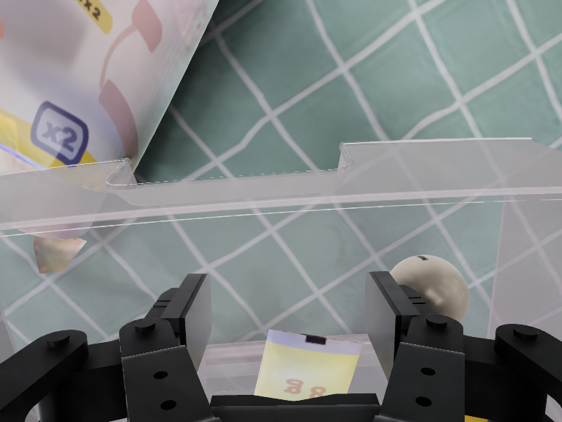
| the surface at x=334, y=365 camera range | 17cm |
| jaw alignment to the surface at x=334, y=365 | right 2cm, down 3cm |
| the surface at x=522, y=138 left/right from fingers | right 8cm |
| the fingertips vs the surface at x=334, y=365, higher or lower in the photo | higher |
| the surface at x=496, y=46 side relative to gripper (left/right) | right |
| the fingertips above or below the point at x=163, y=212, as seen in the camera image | below |
